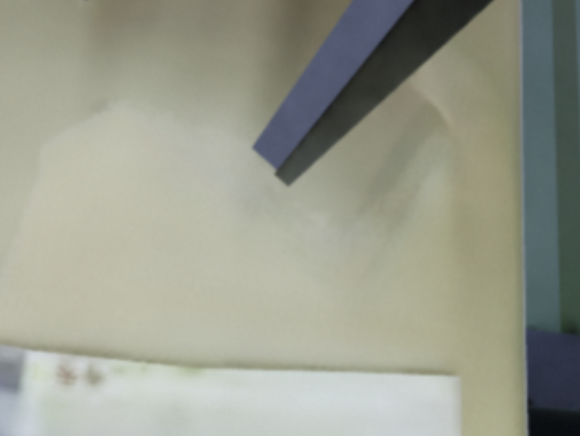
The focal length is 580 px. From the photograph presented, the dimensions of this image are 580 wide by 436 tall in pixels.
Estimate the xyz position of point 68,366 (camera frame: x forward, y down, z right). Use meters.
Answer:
(0.170, 0.046, -0.070)

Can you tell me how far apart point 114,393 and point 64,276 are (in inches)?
1.63

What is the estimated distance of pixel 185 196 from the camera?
0.646 ft

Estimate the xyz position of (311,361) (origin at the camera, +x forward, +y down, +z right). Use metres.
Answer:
(0.191, 0.047, 0.006)

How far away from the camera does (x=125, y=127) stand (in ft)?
0.65

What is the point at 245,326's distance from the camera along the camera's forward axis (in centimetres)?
18.9

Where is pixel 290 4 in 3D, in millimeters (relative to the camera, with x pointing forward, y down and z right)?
(226, -81, -1)

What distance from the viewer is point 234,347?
7.35 inches

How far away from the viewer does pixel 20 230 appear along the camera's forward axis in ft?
0.59

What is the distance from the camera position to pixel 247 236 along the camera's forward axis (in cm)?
19.8

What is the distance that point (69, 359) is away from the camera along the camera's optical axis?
17.1 centimetres

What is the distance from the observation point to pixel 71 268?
7.15 inches

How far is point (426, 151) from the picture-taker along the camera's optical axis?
0.22m
